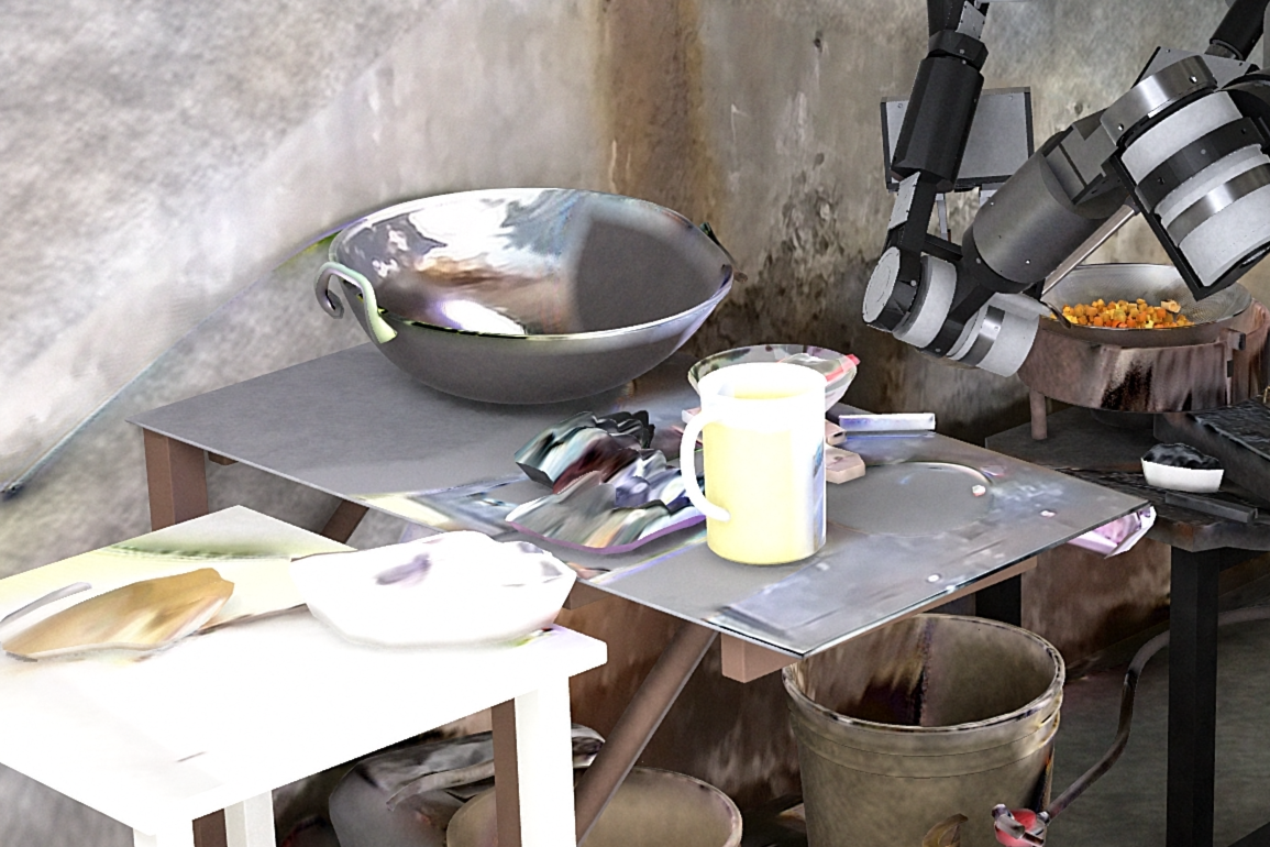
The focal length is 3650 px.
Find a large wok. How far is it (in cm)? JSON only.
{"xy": [529, 318], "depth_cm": 385.9}
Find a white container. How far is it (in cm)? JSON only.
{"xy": [478, 586], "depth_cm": 322.9}
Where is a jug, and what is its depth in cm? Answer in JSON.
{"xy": [771, 516], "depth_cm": 327.5}
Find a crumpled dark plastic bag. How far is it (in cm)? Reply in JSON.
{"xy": [608, 460], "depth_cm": 343.7}
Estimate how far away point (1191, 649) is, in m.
4.089
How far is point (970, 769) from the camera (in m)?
3.926
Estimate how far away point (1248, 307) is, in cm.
419.5
